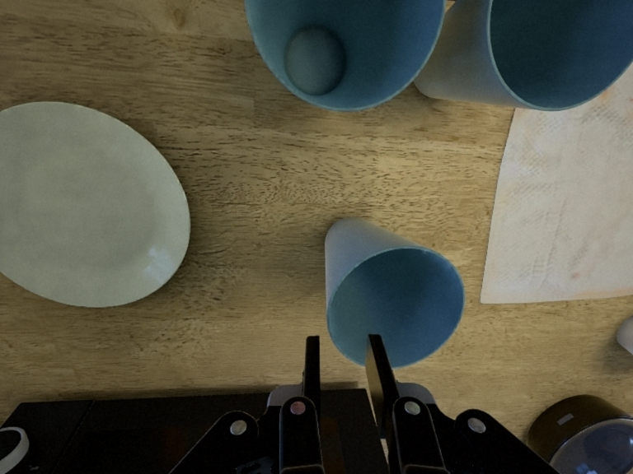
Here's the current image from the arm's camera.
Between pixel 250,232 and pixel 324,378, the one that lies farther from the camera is pixel 324,378.
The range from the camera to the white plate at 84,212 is 260 millimeters.
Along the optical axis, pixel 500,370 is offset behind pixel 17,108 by 173 millimeters.
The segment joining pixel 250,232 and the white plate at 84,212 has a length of 141 millimeters.
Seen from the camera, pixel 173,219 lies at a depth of 263 millimeters.
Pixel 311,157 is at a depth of 273 millimeters.
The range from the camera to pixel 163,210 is 264 millimeters.
